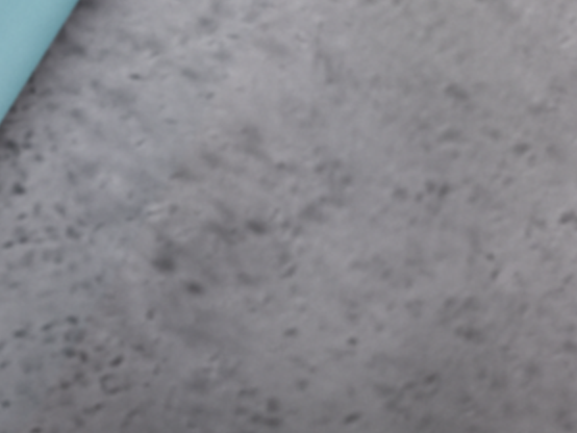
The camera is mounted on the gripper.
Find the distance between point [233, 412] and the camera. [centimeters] 21.4 cm.
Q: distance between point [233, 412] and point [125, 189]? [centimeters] 4.9 cm.
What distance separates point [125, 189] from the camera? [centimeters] 22.4 cm.
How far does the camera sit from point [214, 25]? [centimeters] 23.0 cm.
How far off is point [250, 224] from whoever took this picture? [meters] 0.222 m.
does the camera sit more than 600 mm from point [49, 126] No.
